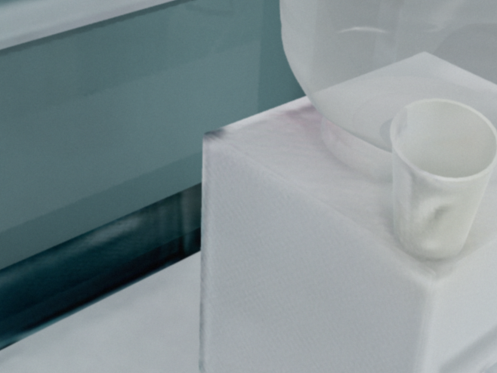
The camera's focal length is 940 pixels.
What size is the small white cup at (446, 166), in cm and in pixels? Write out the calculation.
True size ≈ 12.1 cm
Endpoints: (444, 99), (450, 258)
Apparent size = √((450 − 444)² + (258 − 99)²) = 159 px
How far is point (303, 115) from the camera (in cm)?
87.1
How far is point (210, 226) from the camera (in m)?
0.870
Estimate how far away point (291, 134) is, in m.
0.841
